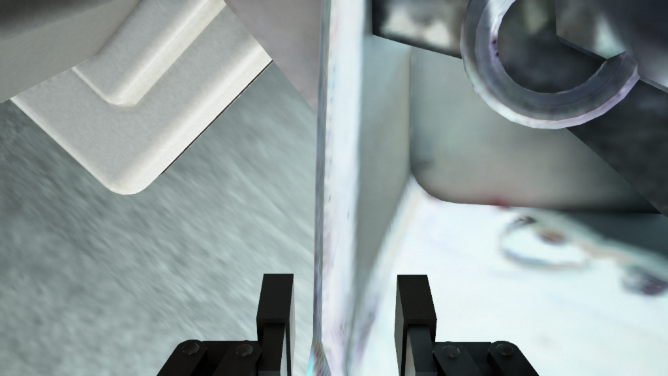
Q: depth from camera for the open metal ring near column 546, row 105
Options: 0.479 m | 0.112 m | 0.231 m
A: 0.112 m
Q: The point at column 648, row 335 vs the point at column 368, row 43: is the first one nearer the camera?
Options: Yes | No
A: No
Q: Quick one: the point at column 522, row 158 nearer the lens than the point at column 573, row 290?
Options: No | Yes
A: No
